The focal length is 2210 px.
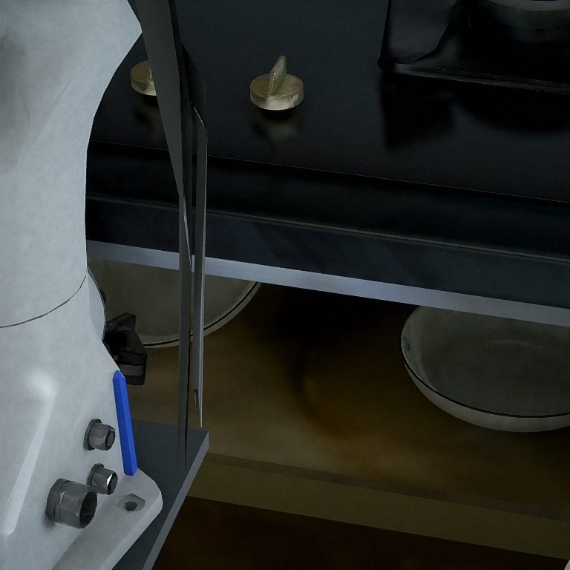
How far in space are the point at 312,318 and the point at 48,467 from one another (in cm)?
81.1

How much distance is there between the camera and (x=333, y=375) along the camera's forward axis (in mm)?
1862

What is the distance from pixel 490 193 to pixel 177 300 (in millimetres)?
443

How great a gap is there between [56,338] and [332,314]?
0.810 m

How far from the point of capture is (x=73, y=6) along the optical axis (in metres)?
1.050

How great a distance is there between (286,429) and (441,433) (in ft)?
0.413

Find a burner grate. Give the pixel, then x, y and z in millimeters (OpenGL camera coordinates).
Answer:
[407,24], at (94, 199, -1688)

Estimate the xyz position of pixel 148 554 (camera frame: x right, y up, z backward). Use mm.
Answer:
(-74, -145, -1194)

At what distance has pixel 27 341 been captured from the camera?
1.135m

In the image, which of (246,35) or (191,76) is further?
(246,35)

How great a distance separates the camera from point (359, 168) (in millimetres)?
1583

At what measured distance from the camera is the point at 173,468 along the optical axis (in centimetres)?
125.8

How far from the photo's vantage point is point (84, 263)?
3.812 feet

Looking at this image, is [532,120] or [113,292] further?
[113,292]

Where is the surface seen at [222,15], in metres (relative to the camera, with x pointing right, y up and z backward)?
(-0.051, 0.218, -1.794)

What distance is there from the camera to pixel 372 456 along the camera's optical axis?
1.768 meters

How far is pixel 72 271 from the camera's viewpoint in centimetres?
114.3

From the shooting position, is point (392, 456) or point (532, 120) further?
point (392, 456)

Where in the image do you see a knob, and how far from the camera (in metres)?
[280, 84], 1.653 metres
